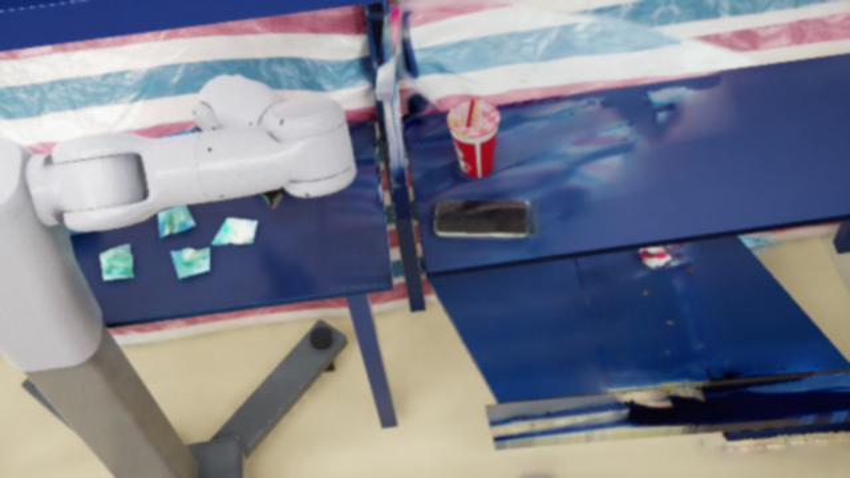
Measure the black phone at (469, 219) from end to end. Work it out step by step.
Physical span ~ 16.7 cm
Endpoints: (435, 219), (527, 219)
Span in the image = 527 - 435 = 92 px
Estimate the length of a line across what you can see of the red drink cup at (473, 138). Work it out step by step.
Physical span ~ 7.8 cm
Endpoints: (453, 138), (496, 138)
Span in the image = 496 - 453 = 43 px
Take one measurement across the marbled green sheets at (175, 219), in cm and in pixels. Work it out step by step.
Physical span ~ 6.0 cm
Endpoints: (159, 224), (191, 215)
Span in the image = sqrt((191 - 159)**2 + (224 - 215)**2) = 33 px
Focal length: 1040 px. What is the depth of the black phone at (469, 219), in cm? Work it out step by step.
Distance from the camera = focal length * physical span / span in the image = 1040 * 16.7 / 92 = 188.8 cm
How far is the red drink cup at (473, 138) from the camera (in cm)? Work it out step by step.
Distance from the camera = focal length * physical span / span in the image = 1040 * 7.8 / 43 = 188.7 cm
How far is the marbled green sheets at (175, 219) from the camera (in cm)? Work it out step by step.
Distance from the camera = focal length * physical span / span in the image = 1040 * 6.0 / 33 = 189.1 cm
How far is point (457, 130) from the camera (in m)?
1.84
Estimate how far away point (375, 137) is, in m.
2.03
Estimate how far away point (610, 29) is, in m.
1.98
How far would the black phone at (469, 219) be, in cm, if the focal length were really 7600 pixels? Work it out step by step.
Distance from the camera = focal length * physical span / span in the image = 7600 * 16.7 / 92 = 1379.6 cm
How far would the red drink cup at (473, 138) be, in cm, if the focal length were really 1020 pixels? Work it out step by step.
Distance from the camera = focal length * physical span / span in the image = 1020 * 7.8 / 43 = 185.0 cm
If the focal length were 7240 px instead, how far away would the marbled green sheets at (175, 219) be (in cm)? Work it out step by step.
Distance from the camera = focal length * physical span / span in the image = 7240 * 6.0 / 33 = 1316.4 cm
